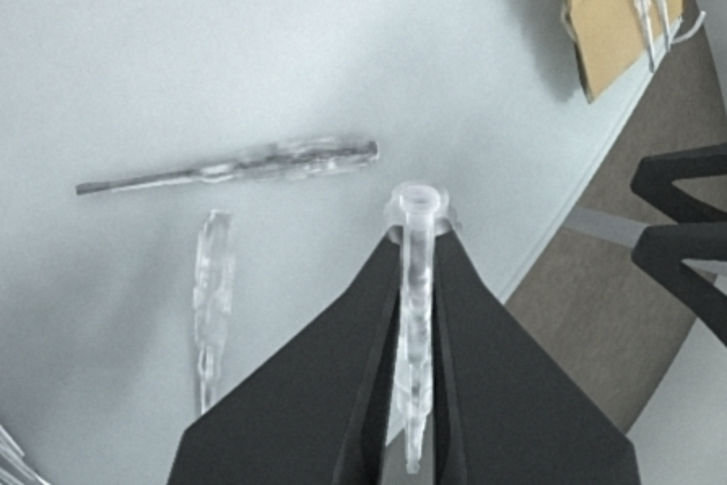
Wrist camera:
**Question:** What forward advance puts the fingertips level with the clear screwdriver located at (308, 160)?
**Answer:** Close to 0.086 meters.

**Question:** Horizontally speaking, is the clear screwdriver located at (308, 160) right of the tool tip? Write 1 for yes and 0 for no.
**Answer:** 0

